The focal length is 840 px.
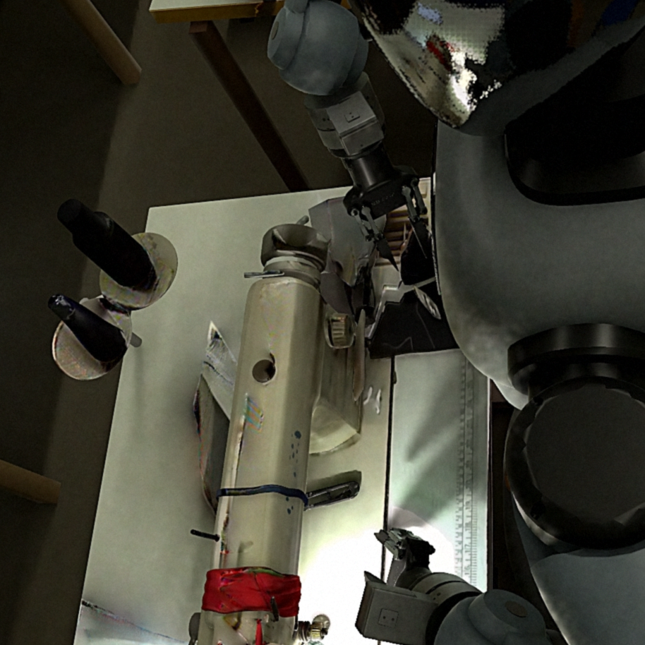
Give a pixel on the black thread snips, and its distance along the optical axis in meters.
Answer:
(356, 489), 1.041 meters

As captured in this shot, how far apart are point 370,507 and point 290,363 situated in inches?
9.32

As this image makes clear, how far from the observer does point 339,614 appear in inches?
39.19

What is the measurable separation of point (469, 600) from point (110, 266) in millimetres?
594

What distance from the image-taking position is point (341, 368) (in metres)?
1.027

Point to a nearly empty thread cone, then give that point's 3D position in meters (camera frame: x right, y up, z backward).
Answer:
(93,333), at (-0.271, -0.013, -1.002)

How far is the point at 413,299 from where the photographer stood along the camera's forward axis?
1.113 meters

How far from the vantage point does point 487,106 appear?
435mm

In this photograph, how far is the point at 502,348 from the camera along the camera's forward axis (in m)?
0.556

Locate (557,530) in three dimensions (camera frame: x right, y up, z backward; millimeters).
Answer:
(130, -115, -463)

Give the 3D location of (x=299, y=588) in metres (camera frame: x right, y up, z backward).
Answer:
(-0.024, -0.273, -0.861)

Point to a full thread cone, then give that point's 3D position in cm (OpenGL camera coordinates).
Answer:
(103,233), at (-25.9, 10.4, -100.1)

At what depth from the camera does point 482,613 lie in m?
0.658

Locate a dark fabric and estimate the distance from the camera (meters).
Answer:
[410, 334], 1.100 meters

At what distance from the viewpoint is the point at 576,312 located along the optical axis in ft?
1.627

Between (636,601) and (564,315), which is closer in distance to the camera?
(636,601)

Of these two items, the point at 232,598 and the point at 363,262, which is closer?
the point at 232,598

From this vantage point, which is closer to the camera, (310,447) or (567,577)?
(567,577)

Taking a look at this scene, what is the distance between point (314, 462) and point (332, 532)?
0.306 feet

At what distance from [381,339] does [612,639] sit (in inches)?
27.09

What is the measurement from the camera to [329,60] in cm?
84.9

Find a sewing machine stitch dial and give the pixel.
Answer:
(339, 336)
